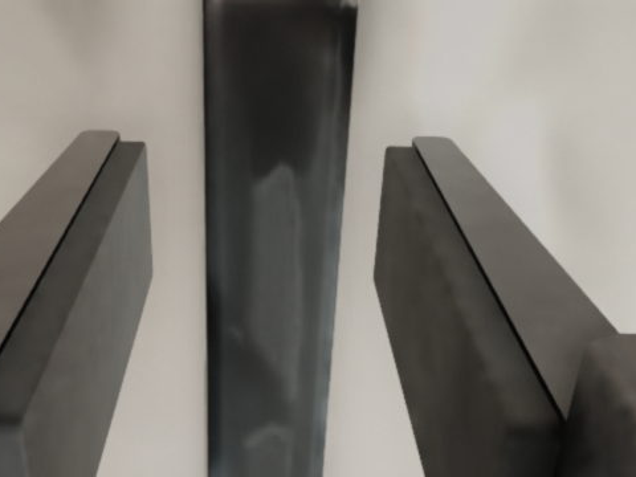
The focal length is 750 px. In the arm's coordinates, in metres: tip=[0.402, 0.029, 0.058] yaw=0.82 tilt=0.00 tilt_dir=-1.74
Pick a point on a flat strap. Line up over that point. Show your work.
Flat strap: at (255, 188)
Where the gripper would land: (265, 147)
Offset right in the image ≈ -0.001 m
Offset up in the image ≈ -0.006 m
Image right, in the arm's axes = (cos(yaw), sin(yaw)) = (cos(0.82), sin(0.82)) = (0.682, 0.731)
Image up, in the arm's axes = (-sin(yaw), cos(yaw)) = (-0.731, 0.682)
Move = offset right × image right + offset up × image up = -0.001 × (0.682, 0.731) + (-0.006) × (-0.731, 0.682) = (0.004, -0.005) m
Target = tip + move = (0.402, 0.029) + (0.004, -0.005) = (0.406, 0.024) m
Distance to move = √(0.004² + (-0.005)²) = 0.006 m
Lined up before moving (within 0.02 m)? 0.006 < 0.02, so yes
